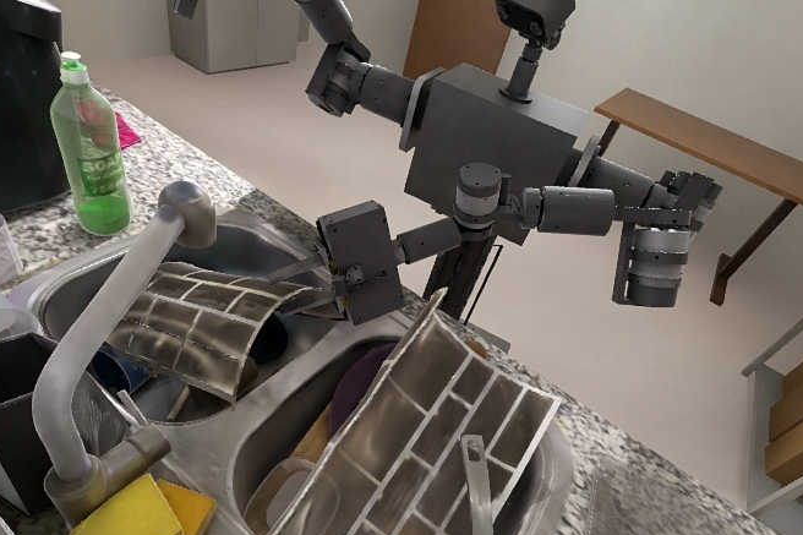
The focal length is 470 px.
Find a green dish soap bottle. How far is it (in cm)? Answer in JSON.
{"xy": [88, 175], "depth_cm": 72.3}
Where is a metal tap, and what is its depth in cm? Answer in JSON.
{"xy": [130, 457], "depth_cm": 48.0}
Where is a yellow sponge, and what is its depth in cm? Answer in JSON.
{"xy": [115, 534], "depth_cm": 44.1}
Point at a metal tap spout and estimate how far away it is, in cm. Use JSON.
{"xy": [59, 430], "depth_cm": 37.4}
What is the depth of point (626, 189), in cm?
87.8
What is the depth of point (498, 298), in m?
2.41
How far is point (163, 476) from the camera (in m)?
0.54
